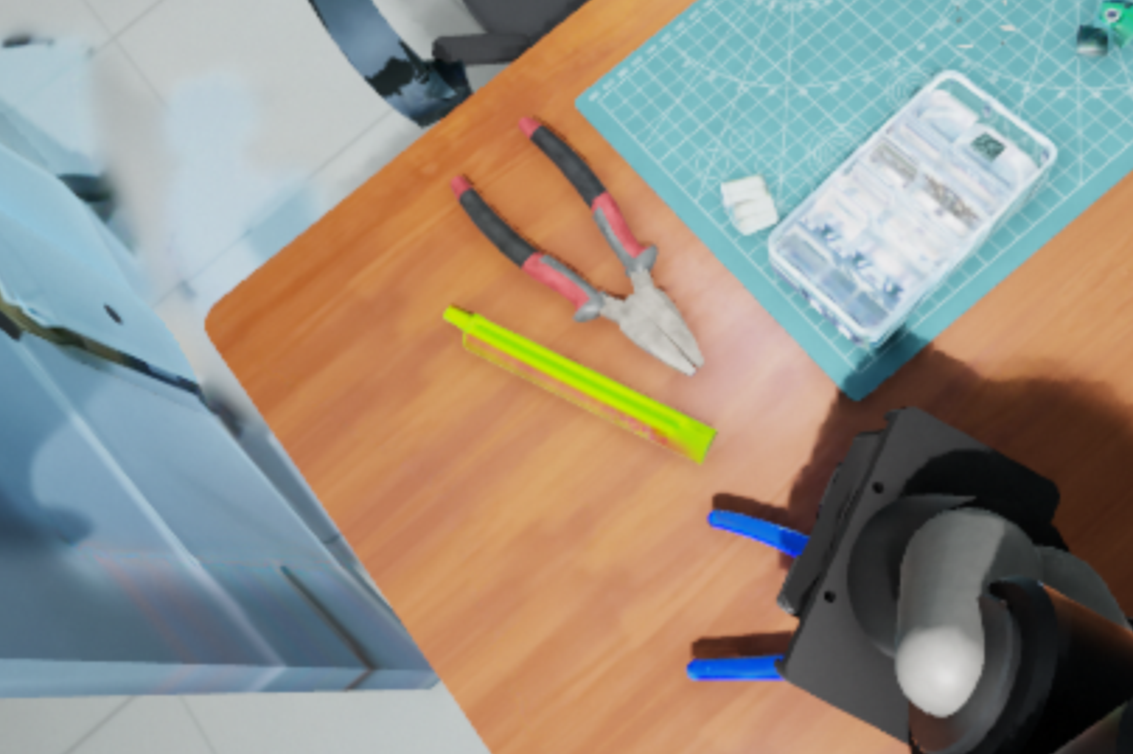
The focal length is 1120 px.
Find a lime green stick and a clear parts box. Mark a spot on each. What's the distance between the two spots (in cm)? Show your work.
Lime green stick: pixel (506, 343), depth ≈ 56.0 cm
Clear parts box: pixel (915, 177), depth ≈ 54.9 cm
Gap in the image plane ≈ 21.7 cm
Depth gap = 56.0 − 54.9 = 1.1 cm
Straight-line distance = √(gap in the image plane² + depth gap²) = √(21.7² + 1.1²) = 21.7 cm
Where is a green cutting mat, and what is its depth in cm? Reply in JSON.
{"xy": [694, 102], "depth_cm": 59.0}
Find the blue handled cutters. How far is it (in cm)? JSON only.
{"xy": [781, 533], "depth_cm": 48.1}
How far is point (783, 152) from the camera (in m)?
0.57
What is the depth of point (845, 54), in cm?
58.2
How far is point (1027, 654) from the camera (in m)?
0.26
